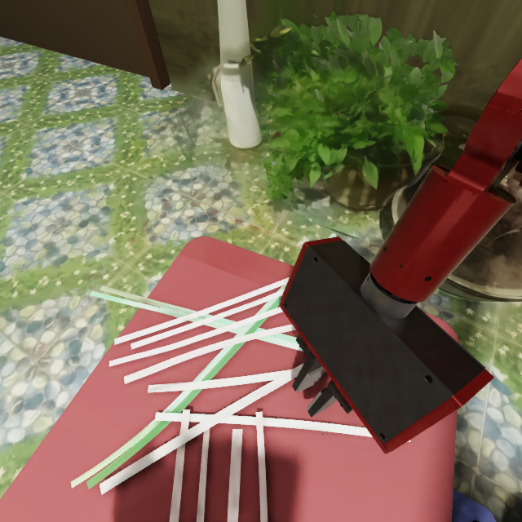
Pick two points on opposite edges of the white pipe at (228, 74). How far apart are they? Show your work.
True size ≈ 16.8 cm
Opposite edges: (213, 76), (252, 72)
Apparent size = √((252 - 213)² + (76 - 72)²) = 39 px
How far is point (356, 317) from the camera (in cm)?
20.6
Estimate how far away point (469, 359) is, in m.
0.181
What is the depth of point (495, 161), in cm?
12.7
